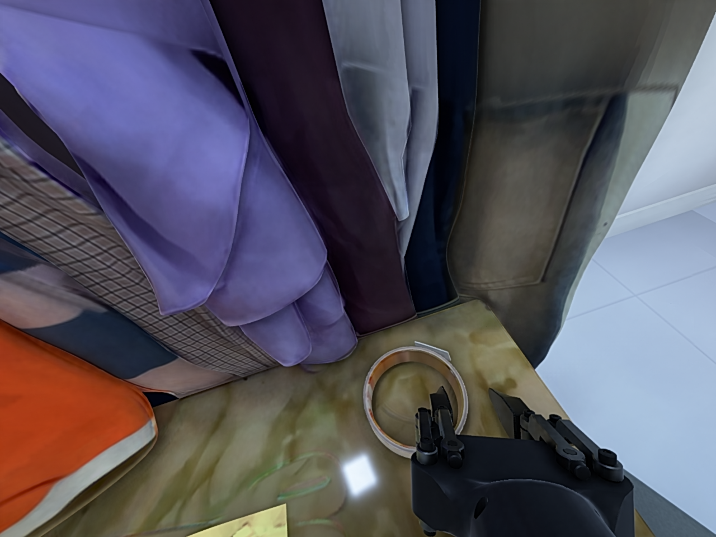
<question>Compute the depth of point (460, 225) in camera coordinates. Roughly is fine.</question>
<answer>0.27 m</answer>
<question>Compute the depth of point (230, 126) in camera coordinates. Roughly is fine.</question>
<answer>0.13 m</answer>
<question>Compute the depth of the tape roll located at (437, 361) in camera coordinates. Roughly is fine.</question>
<answer>0.26 m</answer>
<question>Compute the depth of point (385, 139) in camera coordinates. Roughly is fine.</question>
<answer>0.15 m</answer>
<question>Compute the depth of point (163, 248) in camera coordinates. Roughly is fine.</question>
<answer>0.15 m</answer>
<question>Compute the depth of point (355, 487) in camera coordinates. Roughly is fine.</question>
<answer>0.23 m</answer>
